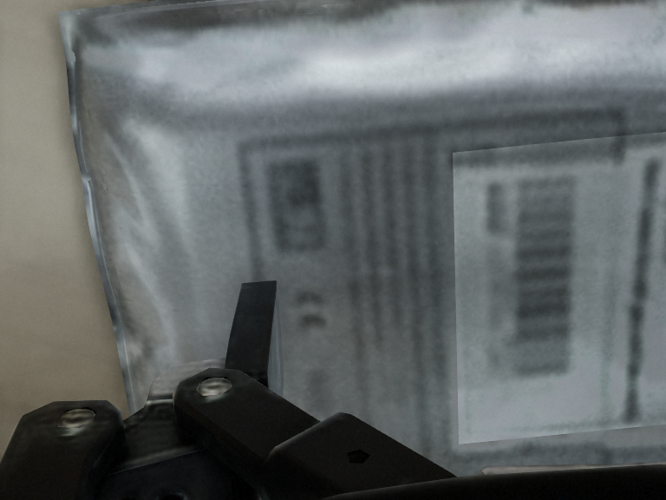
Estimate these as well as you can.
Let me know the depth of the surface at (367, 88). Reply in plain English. Its depth is about 6.5 in.
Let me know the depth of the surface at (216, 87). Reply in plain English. Its depth is about 6.5 in.
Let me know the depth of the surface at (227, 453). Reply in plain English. Its depth is about 3.9 in.
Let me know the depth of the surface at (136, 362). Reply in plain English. Its depth is about 7.6 in.
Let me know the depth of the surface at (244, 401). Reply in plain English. Its depth is about 4.2 in.
